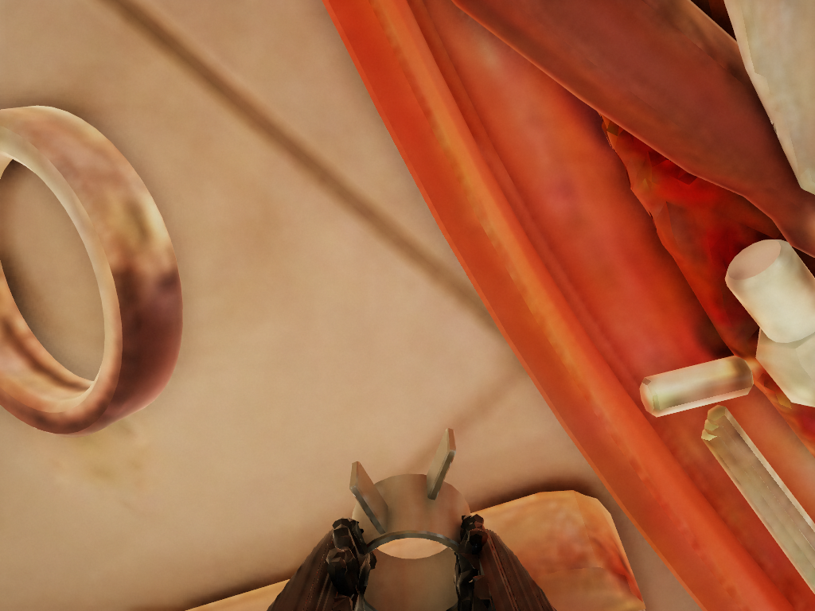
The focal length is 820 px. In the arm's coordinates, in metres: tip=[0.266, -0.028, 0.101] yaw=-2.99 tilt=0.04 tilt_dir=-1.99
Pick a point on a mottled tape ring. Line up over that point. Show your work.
Mottled tape ring: pixel (35, 386)
Going straight down, the gripper lands at: (404, 304)
Offset right in the image ≈ -0.068 m
Offset up in the image ≈ -0.008 m
Image right, in the arm's axes = (cos(yaw), sin(yaw)) = (cos(-2.99), sin(-2.99)) = (-0.989, -0.151)
Image up, in the arm's axes = (-sin(yaw), cos(yaw)) = (0.151, -0.989)
Move = offset right × image right + offset up × image up = -0.068 × (-0.989, -0.151) + (-0.008) × (0.151, -0.989) = (0.066, 0.018) m
Goal = tip + move = (0.266, -0.028) + (0.066, 0.018) = (0.332, -0.010) m
Distance to move = √(0.066² + 0.018²) = 0.068 m
Already lined up (within 0.02 m)? 0.068 ≥ 0.02, so no
